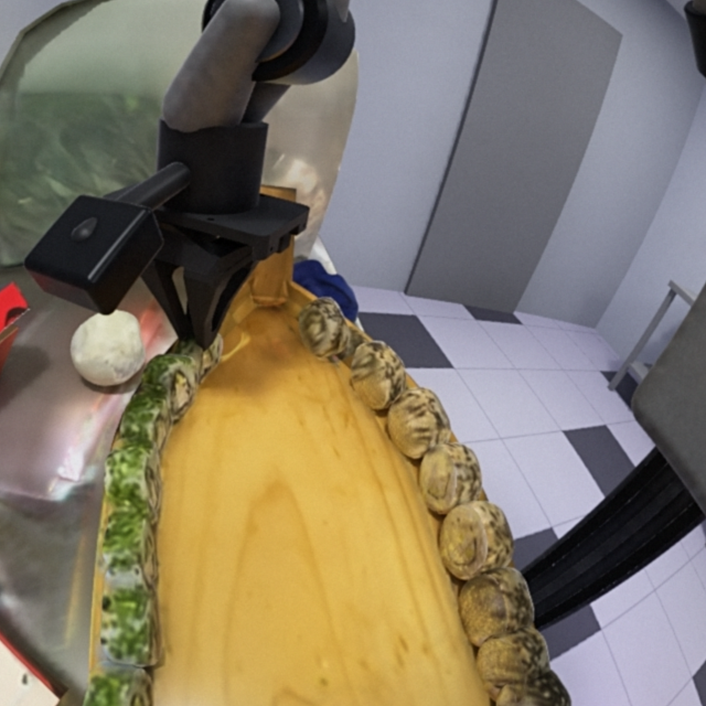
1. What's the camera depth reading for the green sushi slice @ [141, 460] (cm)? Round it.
About 18 centimetres
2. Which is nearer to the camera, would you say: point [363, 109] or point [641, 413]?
Point [641, 413]
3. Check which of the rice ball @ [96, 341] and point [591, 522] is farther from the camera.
Point [591, 522]
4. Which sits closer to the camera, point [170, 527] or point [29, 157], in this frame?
Point [170, 527]
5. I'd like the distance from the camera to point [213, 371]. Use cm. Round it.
About 29 centimetres
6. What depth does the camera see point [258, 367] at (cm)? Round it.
About 31 centimetres
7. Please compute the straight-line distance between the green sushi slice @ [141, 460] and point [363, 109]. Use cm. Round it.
About 202 centimetres
